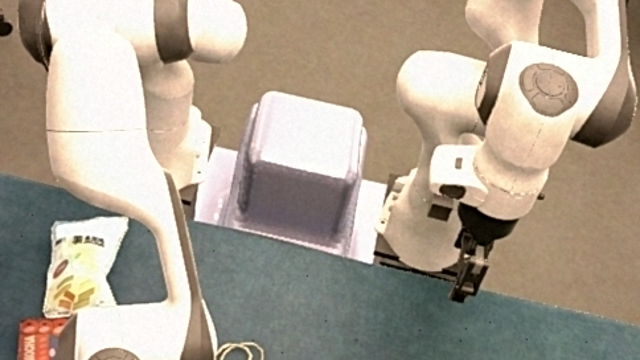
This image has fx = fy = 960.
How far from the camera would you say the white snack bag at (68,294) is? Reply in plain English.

The depth is 1.47 m.

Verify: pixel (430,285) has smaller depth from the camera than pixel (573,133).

No.

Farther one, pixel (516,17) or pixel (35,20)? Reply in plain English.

It's pixel (516,17).

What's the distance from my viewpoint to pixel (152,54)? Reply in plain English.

Roughly 1.14 m from the viewpoint.

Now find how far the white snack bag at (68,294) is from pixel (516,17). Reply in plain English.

Looks like 0.79 m.

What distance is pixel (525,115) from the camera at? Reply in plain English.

It's roughly 1.03 m from the lens.

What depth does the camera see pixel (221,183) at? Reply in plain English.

2.23 m or so.

